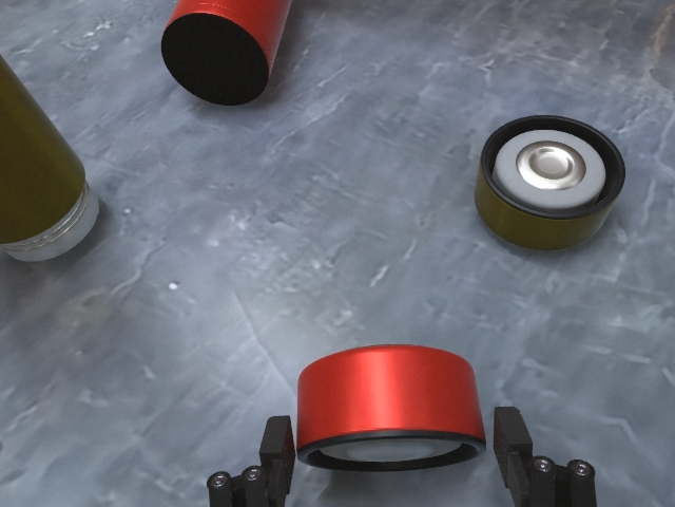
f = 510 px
If the end effector should aim straight at the olive-yellow thermos lid near column 572, row 165, what in-plane move is needed?
A) right 8.8 cm, then down 7.5 cm
B) left 8.8 cm, then down 7.5 cm
C) left 8.8 cm, then up 7.5 cm
D) right 8.8 cm, then up 7.5 cm
D)
The gripper should point straight at the spot at column 609, row 151. How far must it move in each in-plane direction?
A) left 10.7 cm, then down 8.0 cm
B) right 10.7 cm, then down 8.0 cm
C) left 10.7 cm, then up 8.0 cm
D) right 10.7 cm, then up 8.0 cm
D)
I want to know the distance between the gripper fingertips and the spot at column 43, row 232.
A) 12.9 cm
B) 20.1 cm
B)
how far is the spot at column 482, row 206 off the gripper centerline, left or right?
A) left 4.9 cm
B) right 4.9 cm
B)
How far forward is the olive-yellow thermos lid near column 572, row 165, measured from the fingertips along where the gripper points?
A) 10.1 cm
B) 19.5 cm
A)
